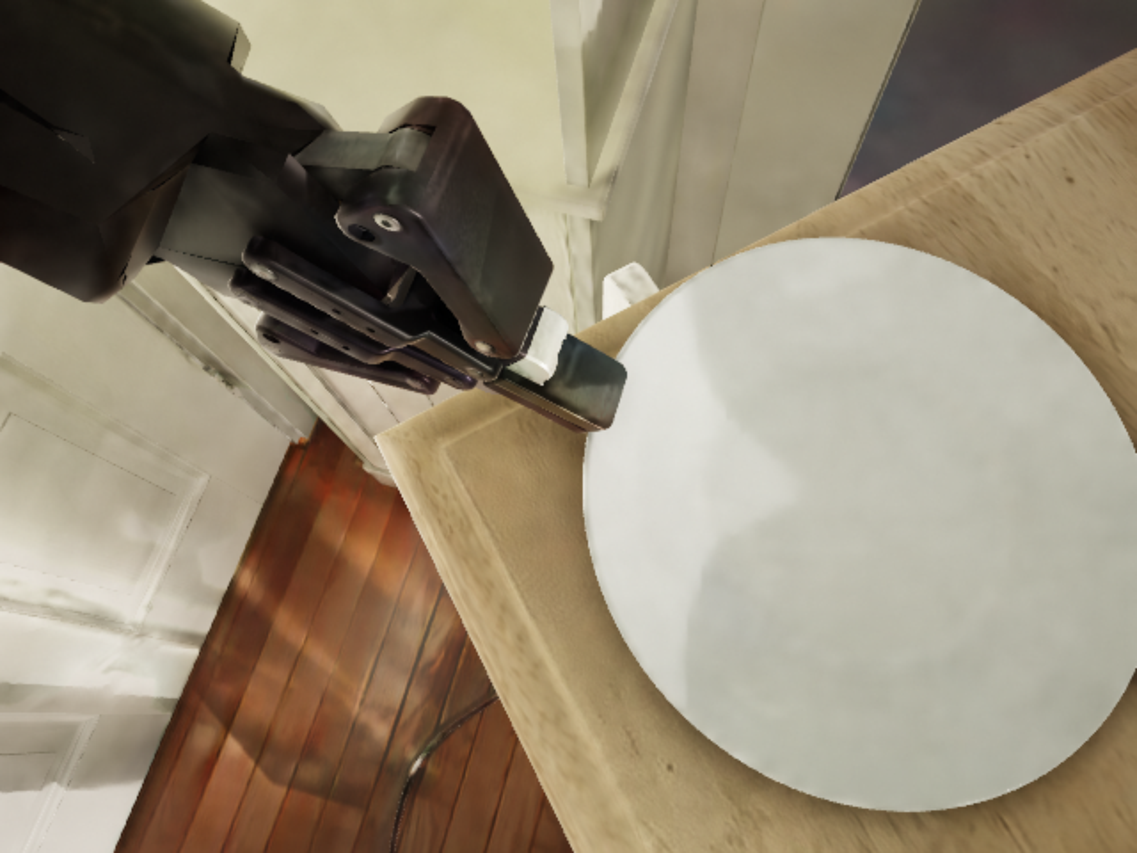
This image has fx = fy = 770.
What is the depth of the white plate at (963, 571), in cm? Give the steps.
Actual size ≈ 17.1 cm
Opposite edges: (859, 240), (859, 806)
Size in pixels = 806 − 240 = 566 px
Depth = focal length × actual size ÷ size in pixels = 770 × 17.1 ÷ 566 = 23.3 cm
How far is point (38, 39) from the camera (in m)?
0.14
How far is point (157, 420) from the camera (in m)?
0.92
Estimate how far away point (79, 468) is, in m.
0.82
